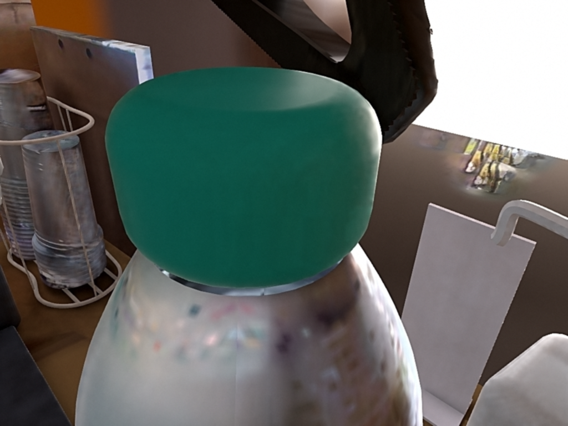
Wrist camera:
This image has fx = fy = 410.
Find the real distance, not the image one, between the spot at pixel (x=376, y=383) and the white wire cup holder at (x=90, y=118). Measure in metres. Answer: About 0.387 metres.
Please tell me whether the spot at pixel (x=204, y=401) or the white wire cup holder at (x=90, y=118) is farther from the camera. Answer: The white wire cup holder at (x=90, y=118).
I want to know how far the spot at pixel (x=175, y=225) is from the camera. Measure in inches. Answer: About 1.3 inches.
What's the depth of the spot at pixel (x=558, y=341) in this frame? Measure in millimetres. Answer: About 174 millimetres.
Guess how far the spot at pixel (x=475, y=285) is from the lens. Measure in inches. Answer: About 10.2 inches.
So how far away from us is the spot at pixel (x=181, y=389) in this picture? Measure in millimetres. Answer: About 39 millimetres.
